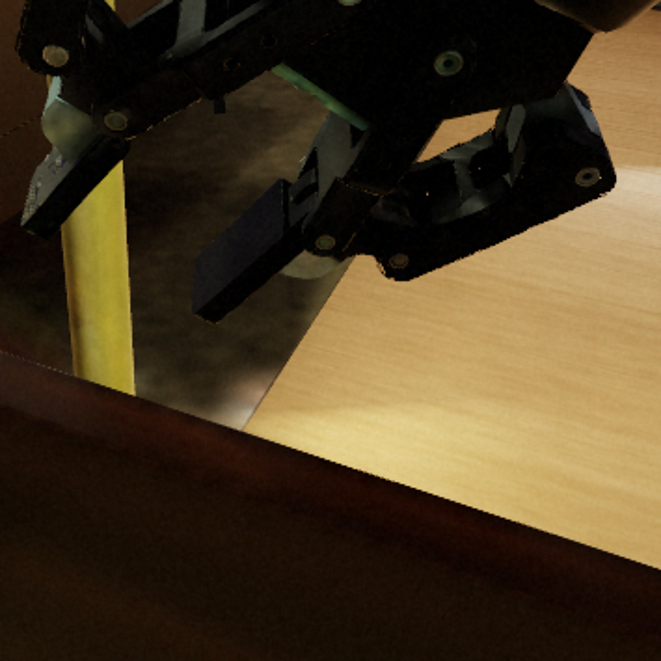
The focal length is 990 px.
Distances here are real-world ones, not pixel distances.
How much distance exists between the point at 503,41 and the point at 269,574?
0.367 ft

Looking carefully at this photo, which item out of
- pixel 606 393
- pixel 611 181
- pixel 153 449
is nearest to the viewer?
pixel 153 449

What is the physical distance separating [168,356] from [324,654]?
67.01 inches

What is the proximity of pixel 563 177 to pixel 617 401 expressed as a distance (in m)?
1.660

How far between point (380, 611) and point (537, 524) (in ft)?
4.678

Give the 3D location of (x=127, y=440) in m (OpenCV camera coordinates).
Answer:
(-0.039, 0.021, 0.188)

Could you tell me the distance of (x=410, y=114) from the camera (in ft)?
0.652

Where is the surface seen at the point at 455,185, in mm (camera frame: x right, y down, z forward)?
(31, -36, 245)

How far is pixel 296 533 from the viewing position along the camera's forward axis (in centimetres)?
17.7

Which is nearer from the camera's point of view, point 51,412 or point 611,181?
point 51,412

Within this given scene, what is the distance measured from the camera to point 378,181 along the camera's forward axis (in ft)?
0.696

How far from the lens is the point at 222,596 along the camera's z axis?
19.5 centimetres

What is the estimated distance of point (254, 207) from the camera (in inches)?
9.91

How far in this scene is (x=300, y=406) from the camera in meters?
1.765

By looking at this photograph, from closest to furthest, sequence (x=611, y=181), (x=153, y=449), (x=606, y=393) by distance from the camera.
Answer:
(x=153, y=449) → (x=611, y=181) → (x=606, y=393)

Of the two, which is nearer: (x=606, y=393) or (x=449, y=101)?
(x=449, y=101)

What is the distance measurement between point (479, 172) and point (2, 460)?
129mm

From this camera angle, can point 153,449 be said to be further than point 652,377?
No

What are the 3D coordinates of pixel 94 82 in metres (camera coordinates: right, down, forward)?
(-0.049, -0.052, 0.200)

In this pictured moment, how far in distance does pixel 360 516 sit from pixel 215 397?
1609 millimetres

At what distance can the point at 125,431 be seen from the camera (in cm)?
19.1

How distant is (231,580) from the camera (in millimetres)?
192

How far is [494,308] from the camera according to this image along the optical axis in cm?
205.1
